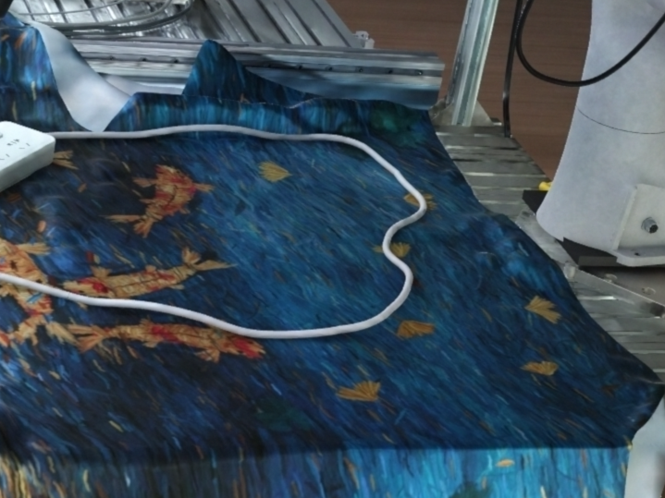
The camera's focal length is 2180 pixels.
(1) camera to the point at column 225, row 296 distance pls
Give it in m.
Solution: 2.22 metres
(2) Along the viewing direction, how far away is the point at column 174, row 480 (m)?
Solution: 1.92 metres
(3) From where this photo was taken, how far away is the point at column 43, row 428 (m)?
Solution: 1.92 metres
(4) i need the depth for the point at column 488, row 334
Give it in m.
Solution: 2.24 metres
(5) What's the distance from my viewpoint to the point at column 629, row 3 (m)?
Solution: 2.35 metres
